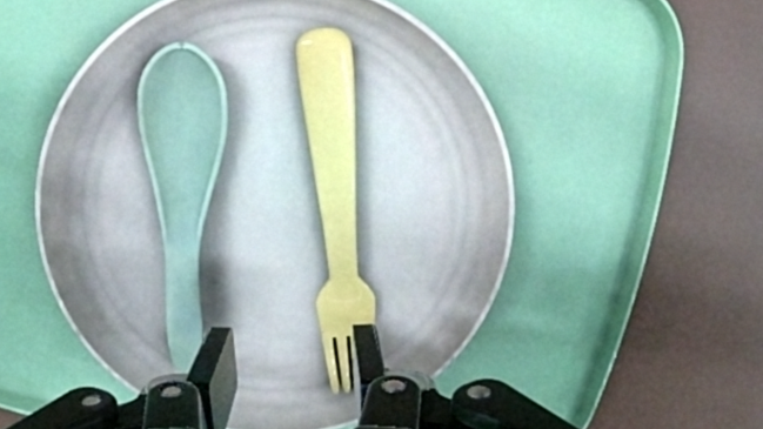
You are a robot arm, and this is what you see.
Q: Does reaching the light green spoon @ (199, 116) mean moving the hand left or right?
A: left
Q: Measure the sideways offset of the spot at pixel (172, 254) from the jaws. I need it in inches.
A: 2.0 left
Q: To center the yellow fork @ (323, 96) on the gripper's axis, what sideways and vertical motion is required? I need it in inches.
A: 0.4 right, 3.0 up
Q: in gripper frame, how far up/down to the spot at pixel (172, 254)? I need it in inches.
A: 0.5 up
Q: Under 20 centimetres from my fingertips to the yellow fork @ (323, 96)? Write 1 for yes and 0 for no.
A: 1
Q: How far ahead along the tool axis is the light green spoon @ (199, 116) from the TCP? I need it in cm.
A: 7.1
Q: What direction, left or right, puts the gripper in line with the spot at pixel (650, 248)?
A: right
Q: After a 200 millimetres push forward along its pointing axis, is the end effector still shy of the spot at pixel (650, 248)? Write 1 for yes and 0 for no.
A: 0
